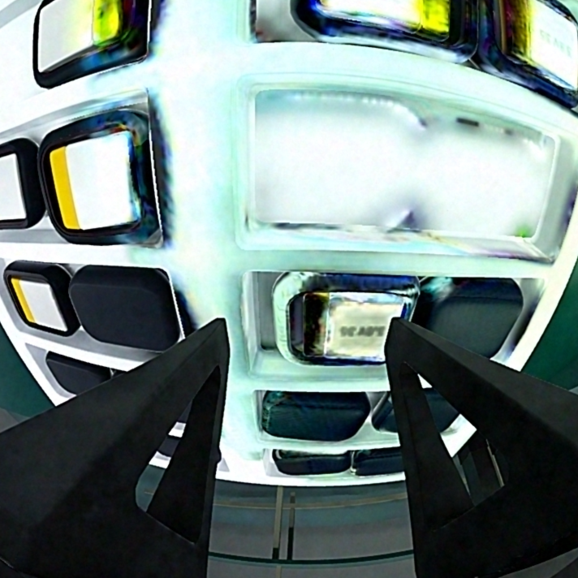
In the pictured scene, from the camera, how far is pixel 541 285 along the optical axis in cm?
8.4

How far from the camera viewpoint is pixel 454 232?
8.8 centimetres

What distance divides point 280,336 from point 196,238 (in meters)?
0.043

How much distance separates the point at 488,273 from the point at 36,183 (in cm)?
16.6

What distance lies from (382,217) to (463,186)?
3.1 centimetres

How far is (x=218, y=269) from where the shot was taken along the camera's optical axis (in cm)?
8.6

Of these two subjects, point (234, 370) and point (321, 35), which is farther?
point (234, 370)

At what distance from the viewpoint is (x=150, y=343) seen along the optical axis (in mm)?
105

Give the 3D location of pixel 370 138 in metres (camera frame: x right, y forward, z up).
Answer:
(0.024, 0.074, 0.044)

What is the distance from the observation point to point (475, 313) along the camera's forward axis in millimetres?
89

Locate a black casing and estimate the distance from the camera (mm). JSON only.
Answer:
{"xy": [80, 207], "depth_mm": 73}

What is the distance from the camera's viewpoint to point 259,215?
0.089m

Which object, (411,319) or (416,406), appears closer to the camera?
(416,406)

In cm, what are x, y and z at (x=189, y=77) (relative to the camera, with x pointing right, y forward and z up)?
(-2.5, 5.6, 5.3)

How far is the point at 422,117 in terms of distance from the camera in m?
0.069

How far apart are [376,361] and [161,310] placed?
81mm

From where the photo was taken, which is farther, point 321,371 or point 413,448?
point 321,371

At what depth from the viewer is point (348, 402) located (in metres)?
0.120
